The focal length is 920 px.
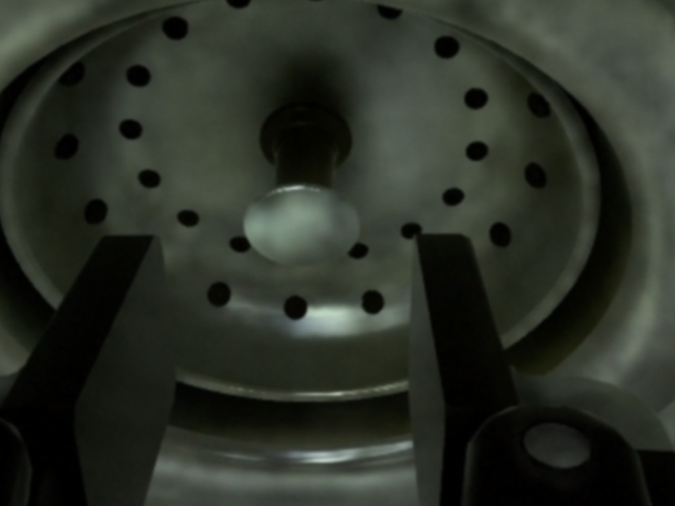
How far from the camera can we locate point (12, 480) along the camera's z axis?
0.199ft

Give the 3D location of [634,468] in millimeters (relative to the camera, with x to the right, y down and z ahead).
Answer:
(20, 14, 60)

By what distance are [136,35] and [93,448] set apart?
0.065 metres

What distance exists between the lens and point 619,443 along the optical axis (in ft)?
0.203

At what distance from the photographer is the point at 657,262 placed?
0.369ft

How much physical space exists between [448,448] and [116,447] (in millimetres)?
31

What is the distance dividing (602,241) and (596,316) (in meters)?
0.011

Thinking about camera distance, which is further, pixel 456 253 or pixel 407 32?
pixel 407 32

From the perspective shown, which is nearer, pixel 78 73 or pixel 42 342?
pixel 42 342

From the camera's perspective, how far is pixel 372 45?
4.91 inches

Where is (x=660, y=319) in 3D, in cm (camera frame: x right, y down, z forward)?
(4.2, 0.9, 11.9)

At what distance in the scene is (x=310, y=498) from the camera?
0.155m

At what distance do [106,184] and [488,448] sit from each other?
0.312ft

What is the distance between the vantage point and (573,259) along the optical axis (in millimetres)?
126

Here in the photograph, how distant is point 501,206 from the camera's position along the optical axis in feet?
0.470

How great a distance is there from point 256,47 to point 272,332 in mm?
53

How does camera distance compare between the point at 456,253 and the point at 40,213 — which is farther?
the point at 40,213

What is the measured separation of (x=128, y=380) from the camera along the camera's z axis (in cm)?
8.8

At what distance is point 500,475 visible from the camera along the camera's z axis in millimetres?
59

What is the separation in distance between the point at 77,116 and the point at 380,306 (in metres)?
0.059

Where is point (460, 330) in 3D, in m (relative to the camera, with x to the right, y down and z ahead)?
(0.011, 0.007, 0.081)
